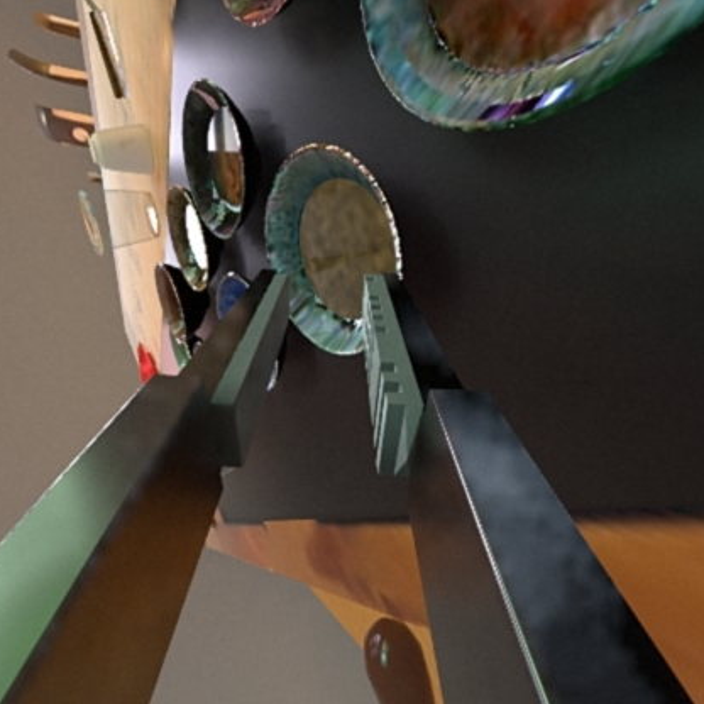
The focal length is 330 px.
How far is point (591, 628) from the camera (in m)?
0.017
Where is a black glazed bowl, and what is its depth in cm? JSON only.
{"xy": [219, 126], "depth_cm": 20.0}
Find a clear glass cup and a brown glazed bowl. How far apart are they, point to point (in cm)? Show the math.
Clear glass cup: at (134, 215), depth ≈ 39.4 cm
Brown glazed bowl: at (185, 303), depth ≈ 30.7 cm
Difference across the image ≈ 14.1 cm
Depth difference = 39.4 − 30.7 = 8.7 cm
Straight-line distance = √(difference across the image² + depth difference²) = √(14.1² + 8.7²) = 16.6 cm
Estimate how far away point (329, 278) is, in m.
0.156
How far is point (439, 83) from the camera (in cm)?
8.8
